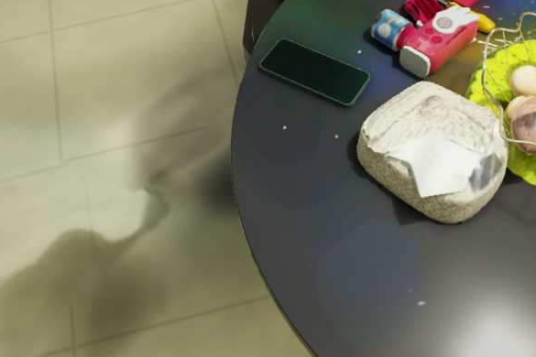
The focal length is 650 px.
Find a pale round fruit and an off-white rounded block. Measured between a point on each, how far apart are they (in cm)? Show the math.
Pale round fruit: at (524, 77), depth ≈ 95.7 cm
Off-white rounded block: at (403, 144), depth ≈ 92.5 cm
Difference in the image plane ≈ 20.8 cm
Depth difference = 95.7 - 92.5 = 3.2 cm
Total distance = √(difference in the image plane² + depth difference²) = √(20.8² + 3.2²) = 21.0 cm
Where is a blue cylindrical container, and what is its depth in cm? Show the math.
Position in the image: (390, 20)
Edge pixels: (382, 42), (399, 14)
Apparent size = √((399 - 382)² + (42 - 14)²) = 33 px
Actual size ≈ 5.3 cm
Depth = focal length × actual size / apparent size = 650 × 5.3 / 33 = 104.4 cm
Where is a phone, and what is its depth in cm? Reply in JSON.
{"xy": [299, 70], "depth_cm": 108.7}
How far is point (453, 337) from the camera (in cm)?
82.4
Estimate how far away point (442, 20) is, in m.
1.065
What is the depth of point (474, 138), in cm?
91.8
